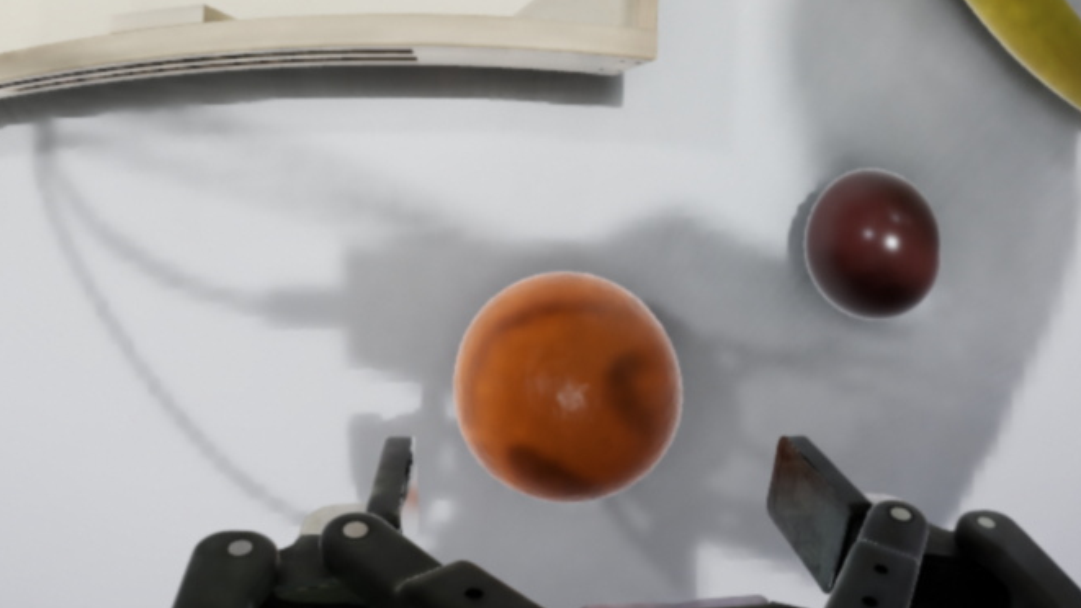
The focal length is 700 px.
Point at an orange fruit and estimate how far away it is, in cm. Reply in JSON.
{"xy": [583, 368], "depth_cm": 18.6}
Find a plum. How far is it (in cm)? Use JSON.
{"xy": [851, 219], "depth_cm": 20.6}
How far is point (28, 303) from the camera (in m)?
0.233
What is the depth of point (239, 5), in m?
0.198
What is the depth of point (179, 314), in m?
0.240
